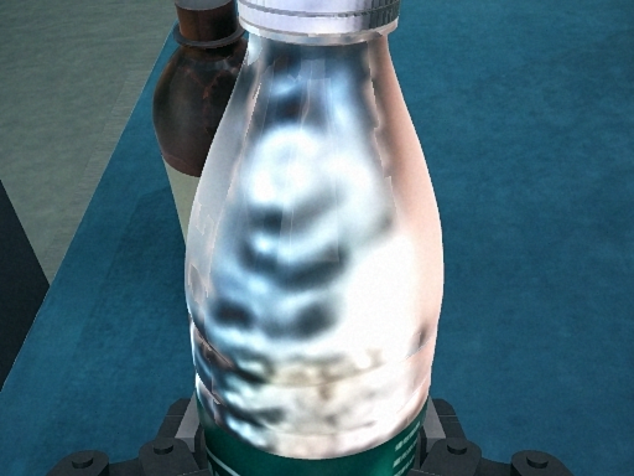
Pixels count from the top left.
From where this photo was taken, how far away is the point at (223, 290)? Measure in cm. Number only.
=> 14.5
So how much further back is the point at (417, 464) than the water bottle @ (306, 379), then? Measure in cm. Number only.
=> 3.3
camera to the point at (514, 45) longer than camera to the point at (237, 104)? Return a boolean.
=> True
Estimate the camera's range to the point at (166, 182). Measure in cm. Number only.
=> 50.0
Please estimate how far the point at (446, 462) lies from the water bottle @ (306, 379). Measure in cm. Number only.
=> 4.3
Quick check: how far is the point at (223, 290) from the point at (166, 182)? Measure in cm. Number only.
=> 37.1
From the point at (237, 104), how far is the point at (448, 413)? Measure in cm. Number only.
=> 11.2
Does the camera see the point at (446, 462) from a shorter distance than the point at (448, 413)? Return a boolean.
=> True
